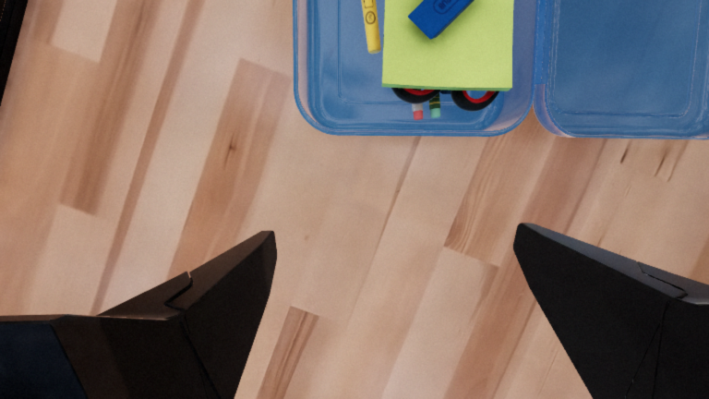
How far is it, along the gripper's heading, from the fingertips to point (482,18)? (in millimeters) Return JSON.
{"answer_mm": 123}

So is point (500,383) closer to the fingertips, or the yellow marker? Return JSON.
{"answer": "yellow marker"}

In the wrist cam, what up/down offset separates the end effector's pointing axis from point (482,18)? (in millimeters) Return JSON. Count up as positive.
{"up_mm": 79}

